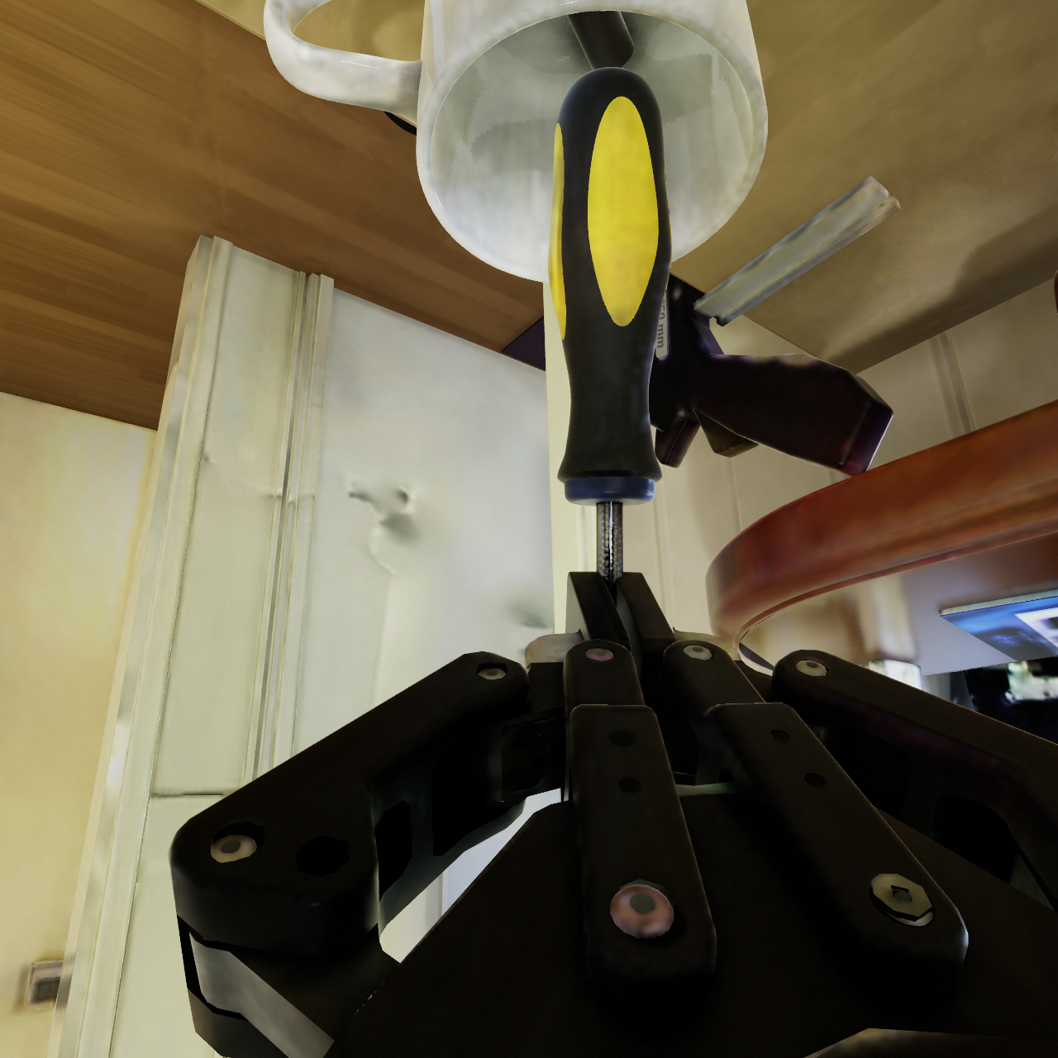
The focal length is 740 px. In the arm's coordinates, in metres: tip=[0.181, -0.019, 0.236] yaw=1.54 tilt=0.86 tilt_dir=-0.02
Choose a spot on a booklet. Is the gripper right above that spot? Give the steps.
Booklet: pixel (1021, 625)
Where the gripper would land: (571, 46)
Offset right in the image ≈ 0.236 m
Offset up in the image ≈ -0.173 m
Image right, in the arm's axes = (cos(yaw), sin(yaw)) = (cos(1.54), sin(1.54)) = (0.031, 1.000)
Image up, in the arm's axes = (-sin(yaw), cos(yaw)) = (-1.000, 0.031)
Move = offset right × image right + offset up × image up = 0.236 × (0.031, 1.000) + (-0.173) × (-1.000, 0.031) = (0.180, 0.231) m
Goal = tip + move = (0.181, -0.019) + (0.180, 0.231) = (0.361, 0.212) m
Length of the move = √(0.180² + 0.231²) = 0.293 m
Lined up (within 0.02 m)? 0.293 ≥ 0.02, so no
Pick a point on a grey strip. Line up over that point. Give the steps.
Grey strip: pixel (863, 213)
Where the gripper would land: (571, 46)
Offset right in the image ≈ 0.135 m
Offset up in the image ≈ -0.073 m
Image right, in the arm's axes = (cos(yaw), sin(yaw)) = (cos(1.54), sin(1.54)) = (0.031, 1.000)
Image up, in the arm's axes = (-sin(yaw), cos(yaw)) = (-1.000, 0.031)
Move = offset right × image right + offset up × image up = 0.135 × (0.031, 1.000) + (-0.073) × (-1.000, 0.031) = (0.077, 0.133) m
Goal = tip + move = (0.181, -0.019) + (0.077, 0.133) = (0.258, 0.114) m
Length of the move = √(0.077² + 0.133²) = 0.154 m
Lined up before the move (within 0.02 m)? 0.154 ≥ 0.02, so no
